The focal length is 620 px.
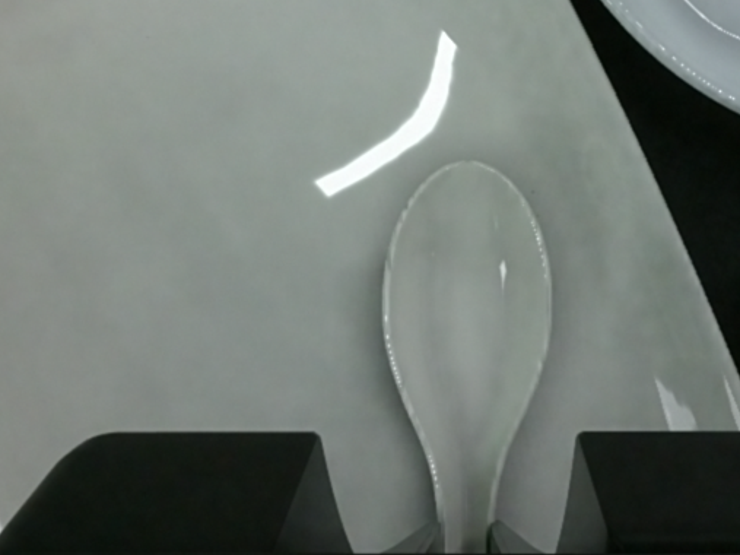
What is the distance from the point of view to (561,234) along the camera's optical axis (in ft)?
0.522

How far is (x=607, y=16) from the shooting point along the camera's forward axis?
166mm

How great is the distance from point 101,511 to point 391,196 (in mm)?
125

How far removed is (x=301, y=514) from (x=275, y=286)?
4.78 inches

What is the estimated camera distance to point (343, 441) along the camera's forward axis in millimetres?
165

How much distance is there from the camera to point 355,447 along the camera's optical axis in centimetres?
16.5

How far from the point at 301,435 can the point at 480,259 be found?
109 millimetres

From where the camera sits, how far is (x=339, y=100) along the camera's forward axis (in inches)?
6.52

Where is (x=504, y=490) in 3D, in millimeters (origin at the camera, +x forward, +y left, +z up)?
(161, -35, -53)

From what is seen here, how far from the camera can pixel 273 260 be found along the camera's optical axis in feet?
0.548

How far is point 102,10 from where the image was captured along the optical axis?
6.81 inches

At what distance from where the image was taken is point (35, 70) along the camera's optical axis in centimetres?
17.5

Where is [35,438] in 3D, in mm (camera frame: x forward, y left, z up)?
(173, 81, -38)

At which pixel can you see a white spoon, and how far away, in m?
[480, 251], 0.152 m
